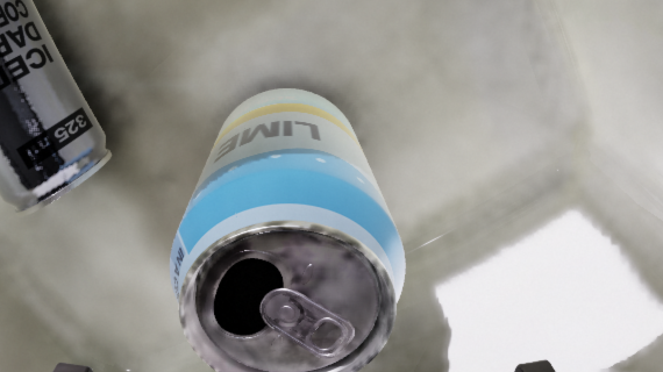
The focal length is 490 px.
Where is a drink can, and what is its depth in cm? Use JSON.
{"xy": [314, 295], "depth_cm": 11.5}
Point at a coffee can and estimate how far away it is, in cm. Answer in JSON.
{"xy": [16, 65], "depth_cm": 17.0}
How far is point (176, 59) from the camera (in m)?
0.217
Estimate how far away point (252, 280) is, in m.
0.130
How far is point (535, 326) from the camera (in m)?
0.165
